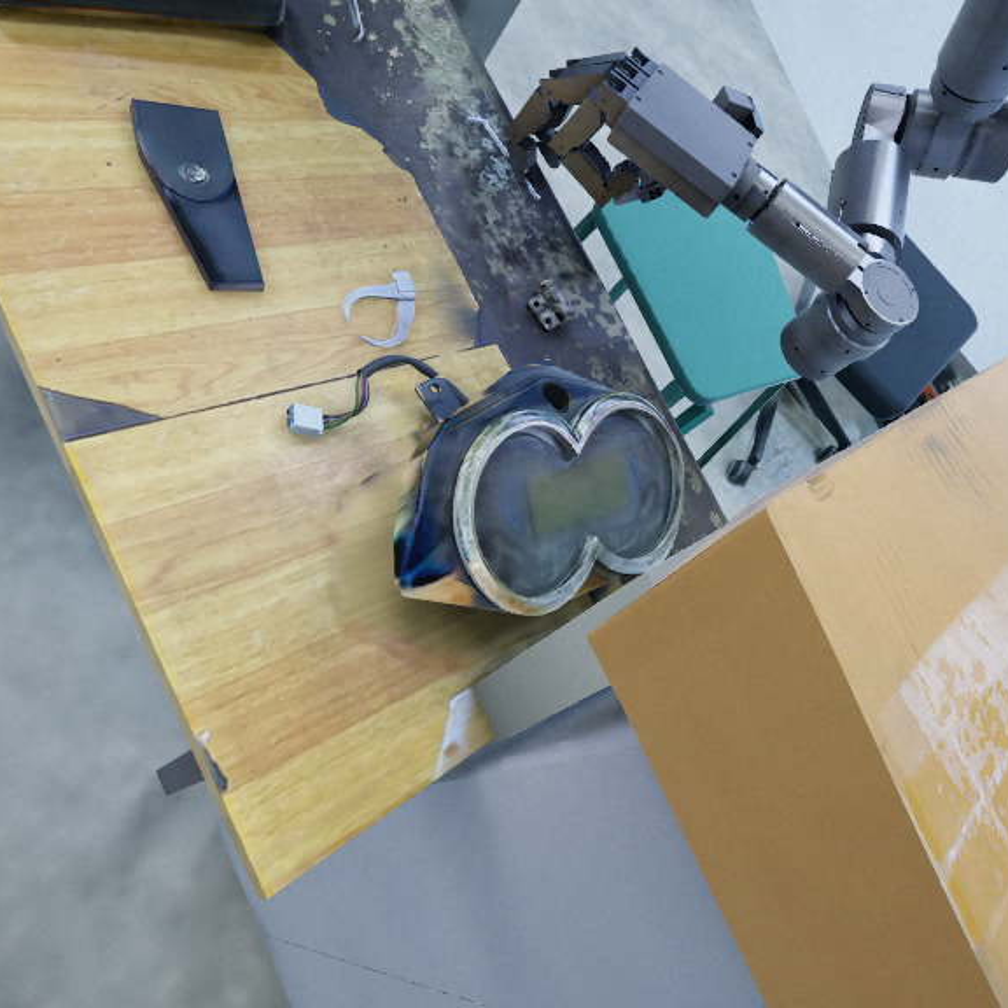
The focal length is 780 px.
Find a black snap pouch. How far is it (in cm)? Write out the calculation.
Location: (200, 219)
Edge pixels: (163, 204), (237, 184)
Apparent span = sqrt((237 - 163)**2 + (204 - 184)**2) = 77 px
Actual span ~ 5.3 cm
Distance = focal length * actual span / apparent span = 780 * 5.3 / 77 = 53.7 cm
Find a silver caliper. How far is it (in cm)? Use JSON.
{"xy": [403, 296], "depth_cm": 58.7}
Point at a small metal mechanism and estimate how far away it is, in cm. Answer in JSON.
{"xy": [552, 310], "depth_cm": 65.6}
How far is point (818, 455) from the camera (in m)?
2.285
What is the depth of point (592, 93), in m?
0.604
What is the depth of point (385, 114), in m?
0.650
